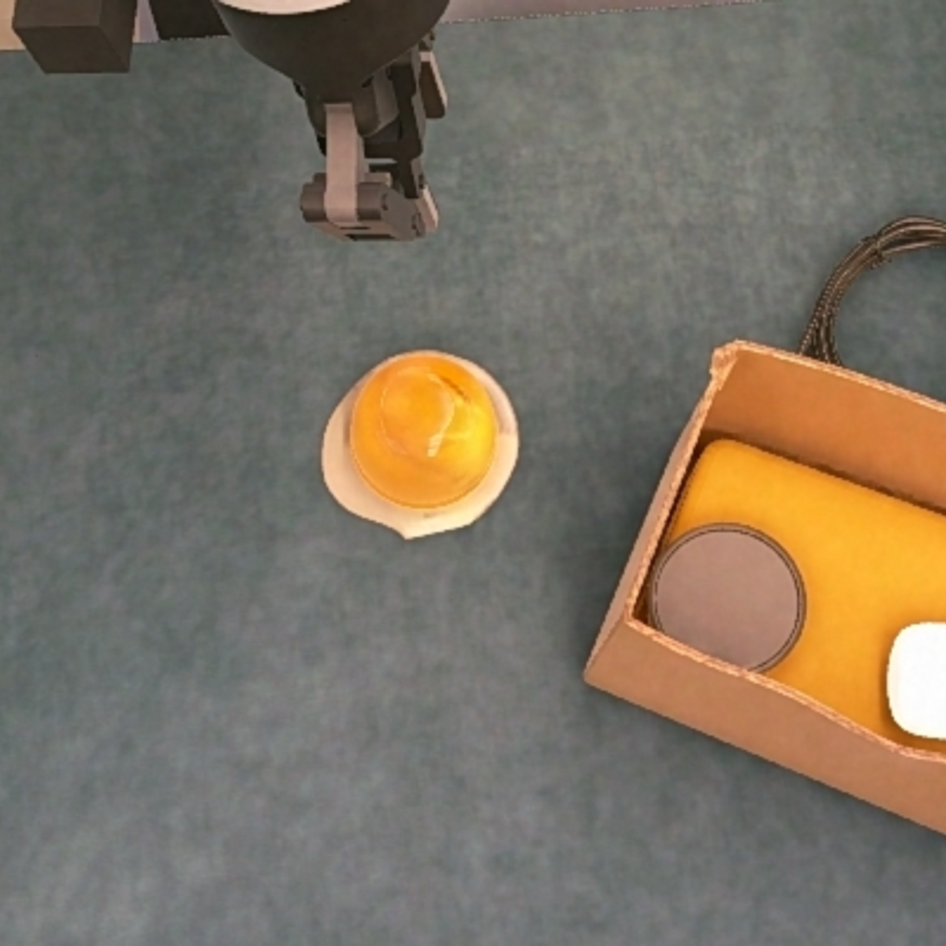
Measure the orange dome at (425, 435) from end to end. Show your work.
Physical size ≈ 9.5 cm
Edges: (381, 524), (464, 359)
Apparent size = √((464 - 381)² + (524 - 359)²) = 185 px
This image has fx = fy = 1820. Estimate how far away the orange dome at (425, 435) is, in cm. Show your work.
Distance = focal length × physical size / apparent size = 1820 × 9.5 / 185 = 93.5 cm
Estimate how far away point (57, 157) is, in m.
0.942
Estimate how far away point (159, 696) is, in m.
0.874
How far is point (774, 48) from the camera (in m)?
0.975
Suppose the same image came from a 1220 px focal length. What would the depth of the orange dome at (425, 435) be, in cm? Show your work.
Distance = focal length × physical size / apparent size = 1220 × 9.5 / 185 = 62.6 cm
